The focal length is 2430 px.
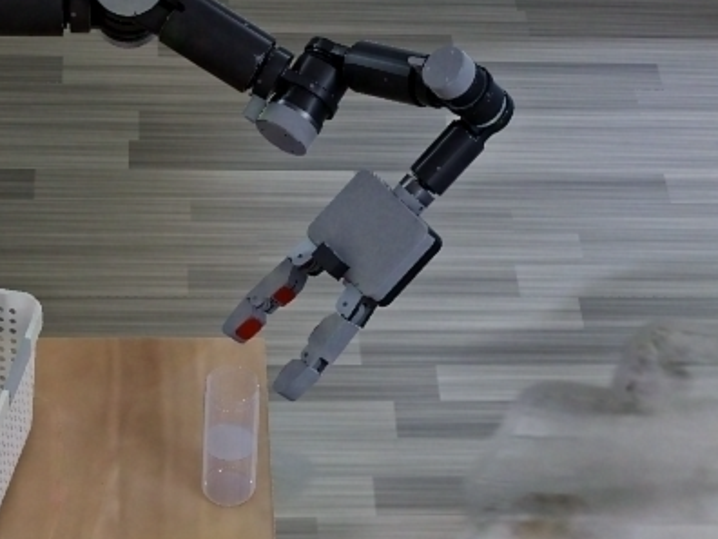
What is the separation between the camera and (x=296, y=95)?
3018 mm

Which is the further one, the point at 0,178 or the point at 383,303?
the point at 0,178

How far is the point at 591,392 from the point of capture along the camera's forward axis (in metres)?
4.358

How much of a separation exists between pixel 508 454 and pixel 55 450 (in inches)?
50.04

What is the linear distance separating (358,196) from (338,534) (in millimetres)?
1204

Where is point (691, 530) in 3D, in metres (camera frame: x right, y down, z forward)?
(0.566, 0.444, 4.118)

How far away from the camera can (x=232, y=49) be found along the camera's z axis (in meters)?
3.015

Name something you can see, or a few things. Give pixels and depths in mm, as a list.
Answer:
- clear plastic cup (222, 400): 2963 mm

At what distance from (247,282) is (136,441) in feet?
4.526

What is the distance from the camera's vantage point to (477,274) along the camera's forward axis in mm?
4580

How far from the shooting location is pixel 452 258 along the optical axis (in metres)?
4.611

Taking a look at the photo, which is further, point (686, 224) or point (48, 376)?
point (686, 224)

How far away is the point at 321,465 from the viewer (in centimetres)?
418.1

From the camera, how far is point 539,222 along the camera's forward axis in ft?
15.446

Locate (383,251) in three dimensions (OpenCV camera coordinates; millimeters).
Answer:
(30, -22, 2934)

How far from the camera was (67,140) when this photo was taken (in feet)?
15.763

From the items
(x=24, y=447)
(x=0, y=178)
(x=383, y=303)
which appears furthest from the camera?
(x=0, y=178)

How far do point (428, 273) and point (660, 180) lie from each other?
0.565 meters
